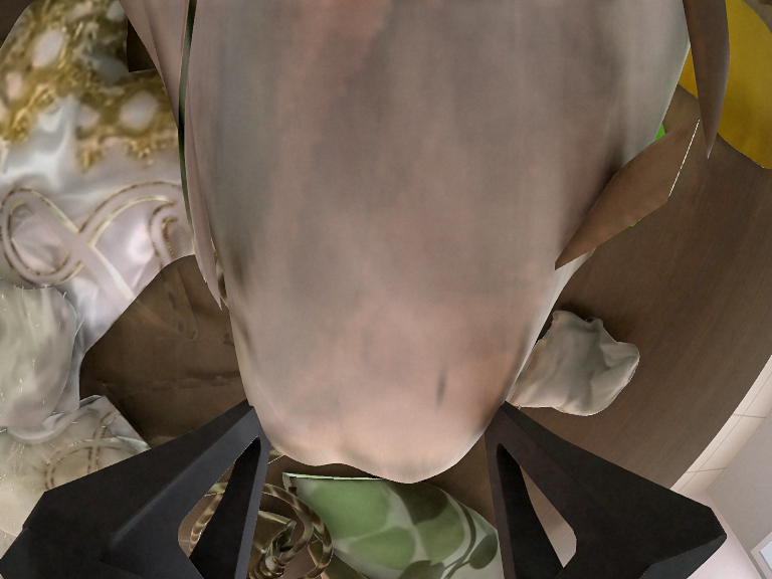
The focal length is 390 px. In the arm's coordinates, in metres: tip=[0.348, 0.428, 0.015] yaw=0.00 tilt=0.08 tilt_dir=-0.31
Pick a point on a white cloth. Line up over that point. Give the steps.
White cloth: pixel (577, 357)
Going straight down, the gripper lands at: (369, 293)
Gap right in the image ≈ 0.121 m
Gap up in the image ≈ -0.037 m
Image right, in the arm's axes = (cos(yaw), sin(yaw)) = (cos(0.00), sin(0.00)) = (1.000, 0.000)
Image up, in the arm's axes = (-sin(yaw), cos(yaw)) = (0.000, 1.000)
Move = gap right × image right + gap up × image up = 0.121 × (1.000, 0.000) + (-0.037) × (0.000, 1.000) = (0.121, -0.037) m
Goal = tip + move = (0.348, 0.428) + (0.121, -0.037) = (0.469, 0.391) m
Length of the move = √(0.121² + (-0.037)²) = 0.127 m
Lined up already (within 0.02 m)? 0.127 ≥ 0.02, so no
